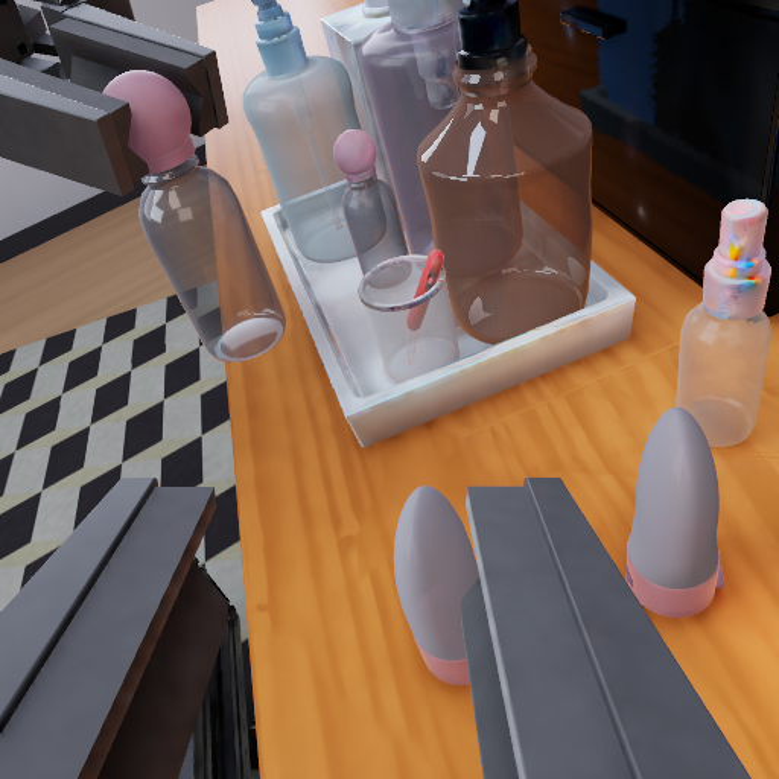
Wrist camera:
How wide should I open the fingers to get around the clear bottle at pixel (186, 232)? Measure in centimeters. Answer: 3.1 cm
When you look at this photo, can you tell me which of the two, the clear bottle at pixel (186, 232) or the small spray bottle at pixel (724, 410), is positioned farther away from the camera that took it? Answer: the small spray bottle
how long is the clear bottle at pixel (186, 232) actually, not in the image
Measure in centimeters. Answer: 6.8 cm
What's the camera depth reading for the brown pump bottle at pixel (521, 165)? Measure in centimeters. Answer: 28.5 cm
